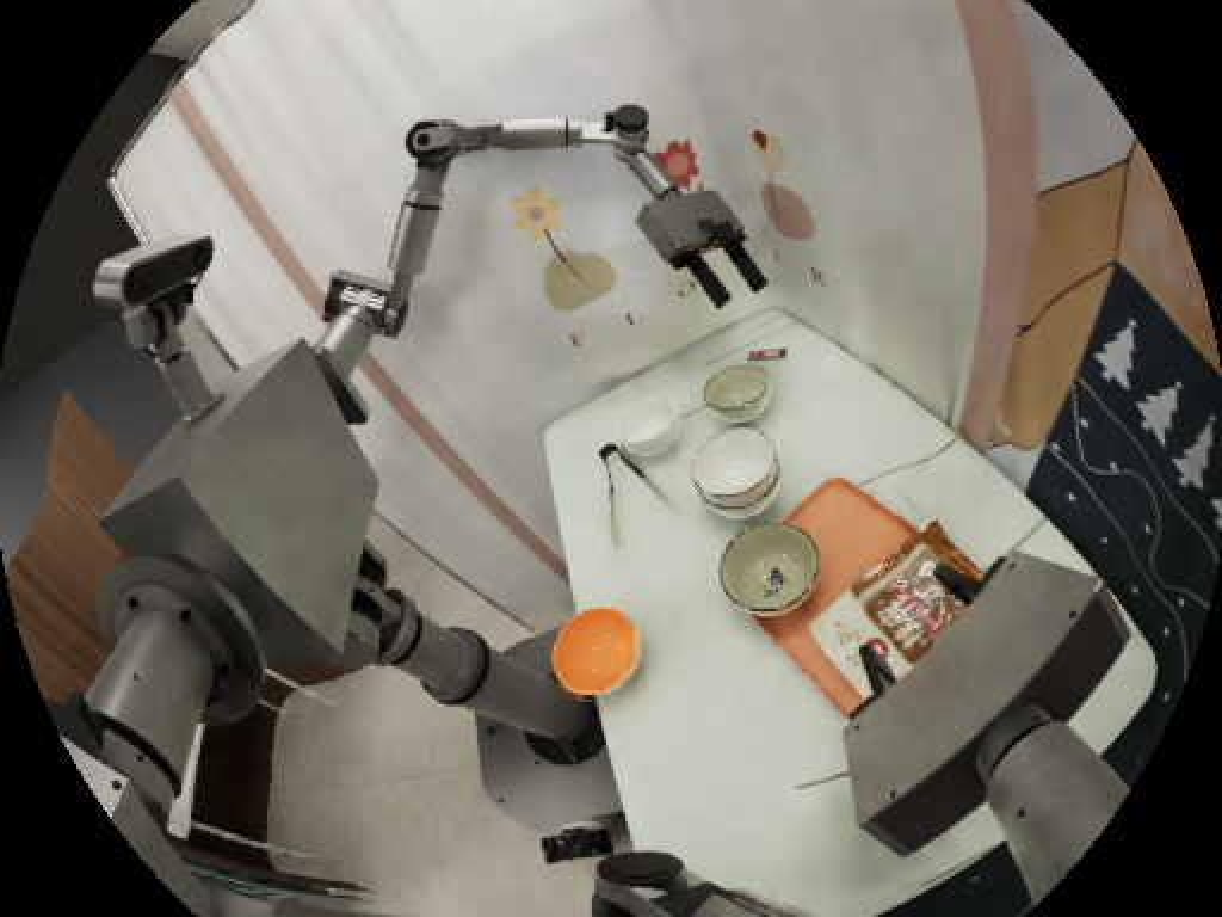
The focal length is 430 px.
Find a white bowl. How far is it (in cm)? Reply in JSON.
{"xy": [652, 428], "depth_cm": 76.8}
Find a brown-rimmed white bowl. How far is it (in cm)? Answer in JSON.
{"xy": [745, 469], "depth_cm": 57.3}
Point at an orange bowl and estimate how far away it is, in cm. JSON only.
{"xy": [595, 650], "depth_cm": 51.7}
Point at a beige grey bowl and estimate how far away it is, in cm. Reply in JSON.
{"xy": [726, 392], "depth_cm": 72.5}
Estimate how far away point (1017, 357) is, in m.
0.29
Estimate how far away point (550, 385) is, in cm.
90.5
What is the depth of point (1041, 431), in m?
0.30
